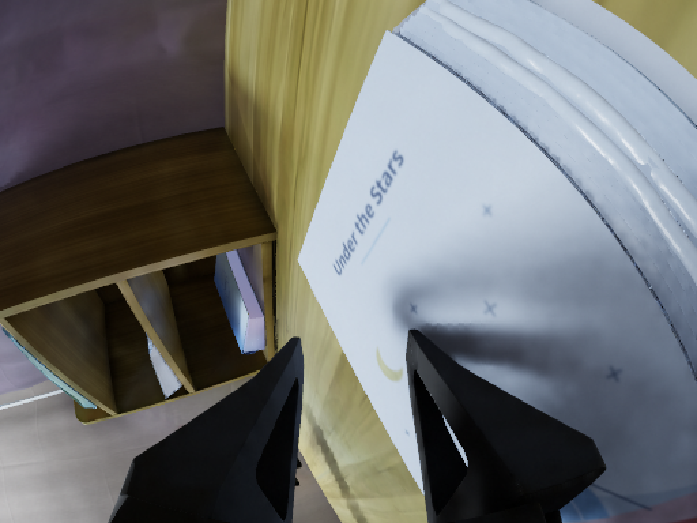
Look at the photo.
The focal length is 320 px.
* **the blue album at (x=249, y=315) camera range (mm):** 404
* **distance from the point at (x=467, y=313) to the blue album at (x=249, y=315) (mm):** 360
* **camera-to-point at (x=109, y=262) distance (mm):** 247
* **sensor-to-point at (x=336, y=117) distance (mm):** 164
* **nearer to lens (the point at (x=282, y=380) / the point at (x=244, y=22)):** point at (x=282, y=380)
